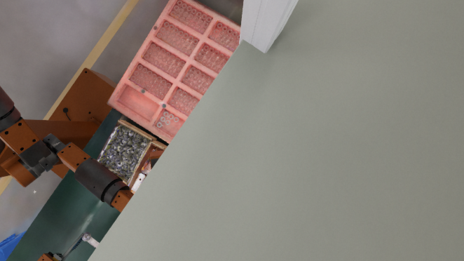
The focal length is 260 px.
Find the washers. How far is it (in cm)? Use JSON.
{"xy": [155, 59], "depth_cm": 83.1}
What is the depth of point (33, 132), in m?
0.534
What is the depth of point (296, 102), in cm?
34.8
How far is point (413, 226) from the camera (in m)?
0.329
